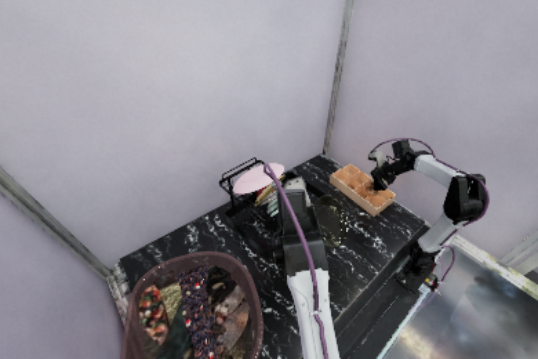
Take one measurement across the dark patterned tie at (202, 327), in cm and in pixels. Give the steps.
Physical size ≈ 8.0 cm
Edges: (186, 330), (213, 326)
Size in pixels = √((213 - 186)² + (330 - 326)²) = 27 px
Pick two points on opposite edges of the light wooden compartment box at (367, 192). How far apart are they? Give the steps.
Physical size ≈ 32.3 cm
Edges: (338, 170), (386, 207)
Size in pixels = √((386 - 338)² + (207 - 170)²) = 61 px
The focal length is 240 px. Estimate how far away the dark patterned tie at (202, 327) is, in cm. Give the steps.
Distance = focal length × physical size / size in pixels = 240 × 8.0 / 27 = 71.1 cm
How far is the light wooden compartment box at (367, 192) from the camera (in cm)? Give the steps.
Distance = focal length × physical size / size in pixels = 240 × 32.3 / 61 = 127.1 cm
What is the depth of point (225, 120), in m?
0.927
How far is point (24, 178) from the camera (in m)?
0.610
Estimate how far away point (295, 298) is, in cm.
36.0
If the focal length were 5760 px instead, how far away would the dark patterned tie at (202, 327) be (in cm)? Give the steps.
Distance = focal length × physical size / size in pixels = 5760 × 8.0 / 27 = 1706.7 cm
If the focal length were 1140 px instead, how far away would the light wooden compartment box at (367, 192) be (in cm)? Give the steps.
Distance = focal length × physical size / size in pixels = 1140 × 32.3 / 61 = 603.6 cm
